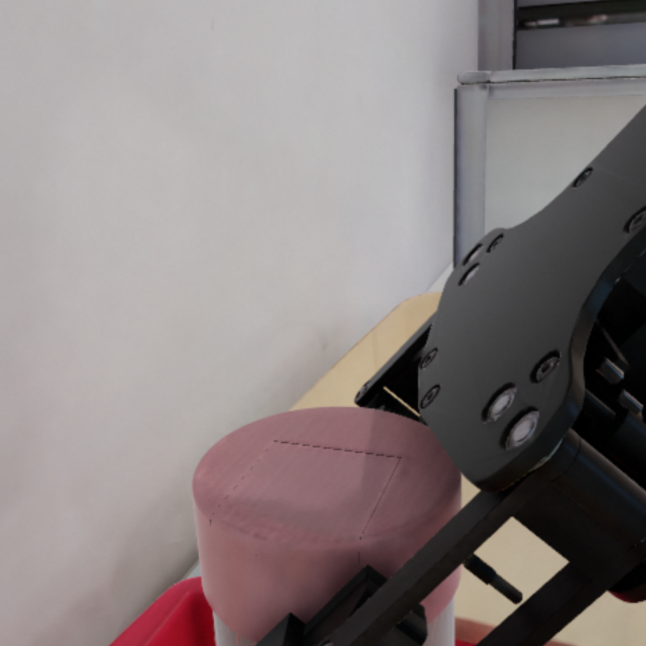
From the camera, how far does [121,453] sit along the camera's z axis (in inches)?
13.55

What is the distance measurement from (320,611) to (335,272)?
468mm

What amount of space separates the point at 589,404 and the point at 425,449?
2.06 inches

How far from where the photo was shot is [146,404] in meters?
0.359

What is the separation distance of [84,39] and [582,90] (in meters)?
0.478

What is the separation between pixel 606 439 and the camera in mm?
93

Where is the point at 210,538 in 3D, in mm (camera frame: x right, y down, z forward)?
(-19, 36, 127)

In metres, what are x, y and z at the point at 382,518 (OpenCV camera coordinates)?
(0.010, 0.032, 0.121)

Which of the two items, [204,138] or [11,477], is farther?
[204,138]

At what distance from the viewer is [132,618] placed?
36.3 cm

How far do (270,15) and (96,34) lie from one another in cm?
16.7

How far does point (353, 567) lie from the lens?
11.7cm

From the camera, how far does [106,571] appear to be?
34.1 centimetres

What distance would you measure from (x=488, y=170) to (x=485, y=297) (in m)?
0.590

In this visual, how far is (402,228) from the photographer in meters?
0.741

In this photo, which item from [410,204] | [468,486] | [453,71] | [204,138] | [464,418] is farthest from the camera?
[453,71]

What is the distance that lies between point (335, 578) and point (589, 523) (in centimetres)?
4.5

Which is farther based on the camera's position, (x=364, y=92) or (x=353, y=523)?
(x=364, y=92)

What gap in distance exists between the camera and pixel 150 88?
0.342 m

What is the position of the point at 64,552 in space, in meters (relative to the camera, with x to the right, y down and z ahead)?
(-0.108, 0.095, 0.314)

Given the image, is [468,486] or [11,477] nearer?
[11,477]

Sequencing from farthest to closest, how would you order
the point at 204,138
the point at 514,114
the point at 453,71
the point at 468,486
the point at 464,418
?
the point at 453,71, the point at 514,114, the point at 468,486, the point at 204,138, the point at 464,418

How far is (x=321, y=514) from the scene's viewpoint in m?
0.123
